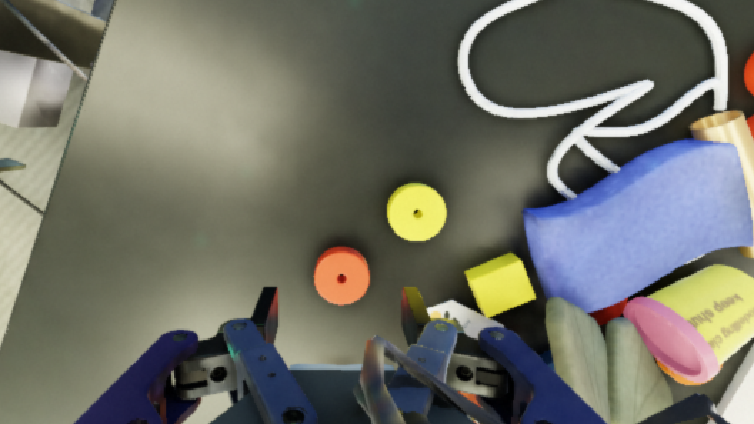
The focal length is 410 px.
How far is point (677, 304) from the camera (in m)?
0.228
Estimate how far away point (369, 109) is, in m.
0.245
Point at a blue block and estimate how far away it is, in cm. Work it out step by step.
Position in the image: (697, 207)
Edges: (619, 171), (663, 275)
Size in the image = √((663 - 619)² + (275 - 171)²) = 113 px
Actual size ≈ 6.4 cm
Depth = focal length × actual size / size in the image = 410 × 6.4 / 113 = 23.2 cm
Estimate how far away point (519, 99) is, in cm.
24.3
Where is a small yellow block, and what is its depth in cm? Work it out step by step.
Position in the image: (489, 284)
Edges: (474, 295), (526, 273)
Size in the image = √((526 - 474)² + (295 - 273)²) = 56 px
Actual size ≈ 3.3 cm
Depth = focal length × actual size / size in the image = 410 × 3.3 / 56 = 24.2 cm
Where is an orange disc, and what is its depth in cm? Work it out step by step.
Position in the image: (353, 284)
Edges: (342, 247), (342, 304)
Size in the image = 304 - 247 = 57 px
Actual size ≈ 3.5 cm
Depth = focal length × actual size / size in the image = 410 × 3.5 / 57 = 25.2 cm
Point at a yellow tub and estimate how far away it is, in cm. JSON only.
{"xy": [716, 291], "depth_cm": 22.7}
